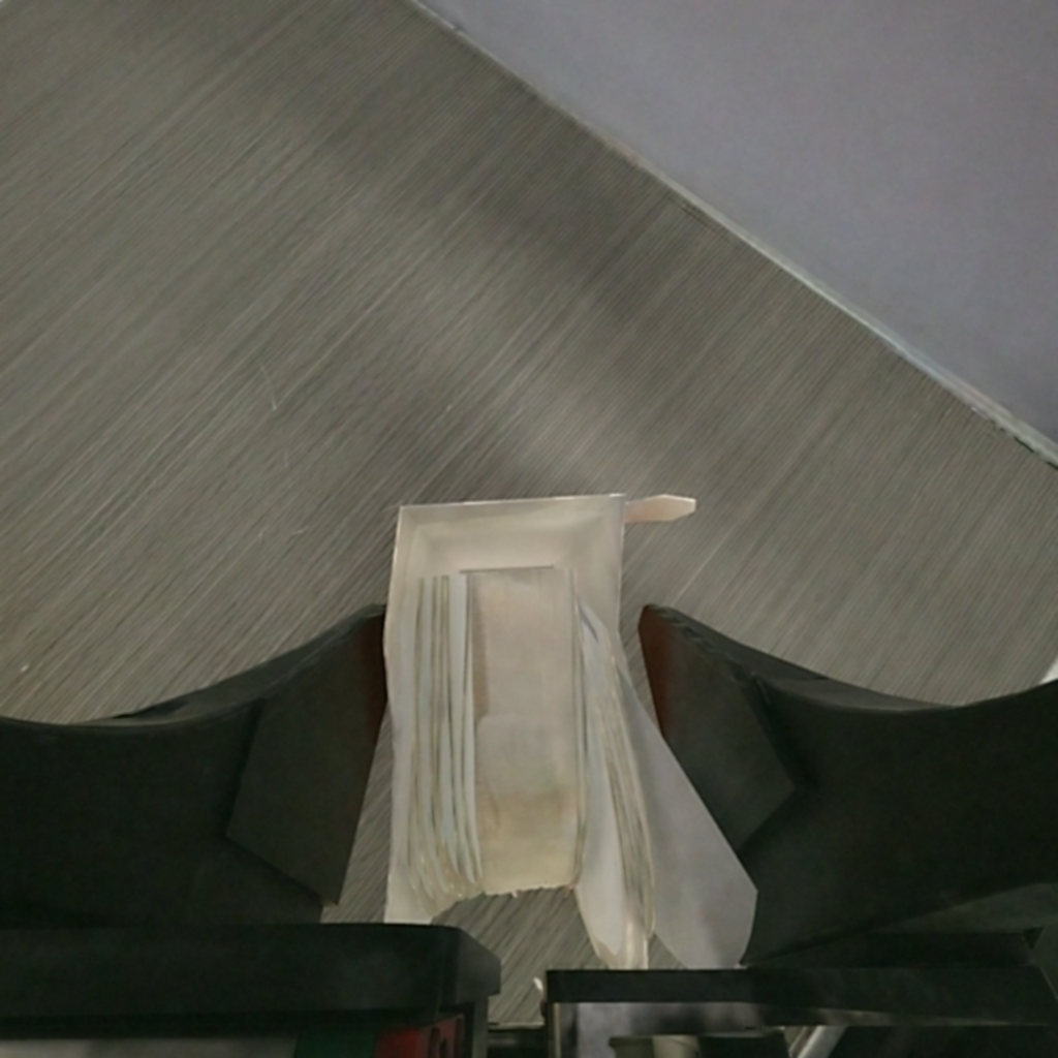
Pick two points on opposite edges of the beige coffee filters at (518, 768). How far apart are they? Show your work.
Real size ≈ 5.9 cm
Opposite edges: (411, 768), (639, 768)
Size in the image = 639 - 411 = 228 px
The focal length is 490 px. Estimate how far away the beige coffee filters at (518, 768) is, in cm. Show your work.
Depth = focal length * real size / size in the image = 490 * 5.9 / 228 = 12.7 cm
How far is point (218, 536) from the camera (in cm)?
24.7
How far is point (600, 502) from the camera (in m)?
0.127
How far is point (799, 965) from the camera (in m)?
0.078
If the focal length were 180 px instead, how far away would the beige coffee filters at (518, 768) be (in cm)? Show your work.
Depth = focal length * real size / size in the image = 180 * 5.9 / 228 = 4.7 cm
